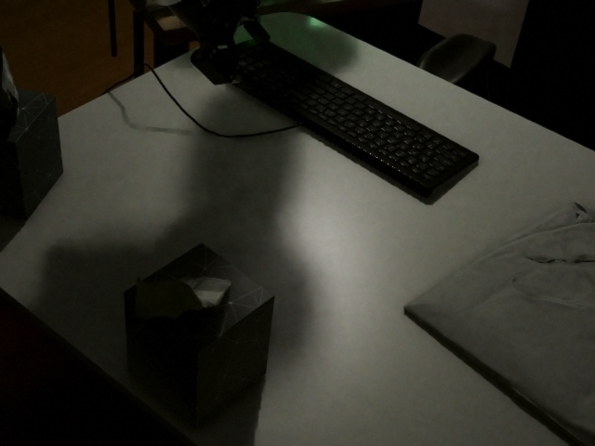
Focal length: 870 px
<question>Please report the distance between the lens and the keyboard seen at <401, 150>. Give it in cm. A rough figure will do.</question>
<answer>126 centimeters.</answer>
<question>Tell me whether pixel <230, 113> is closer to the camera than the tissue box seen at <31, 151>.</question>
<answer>No.</answer>
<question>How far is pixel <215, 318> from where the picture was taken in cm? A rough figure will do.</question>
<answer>84 centimeters.</answer>
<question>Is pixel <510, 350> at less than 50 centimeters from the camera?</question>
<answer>No.</answer>
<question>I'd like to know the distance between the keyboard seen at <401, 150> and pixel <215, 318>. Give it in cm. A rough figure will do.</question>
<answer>51 centimeters.</answer>
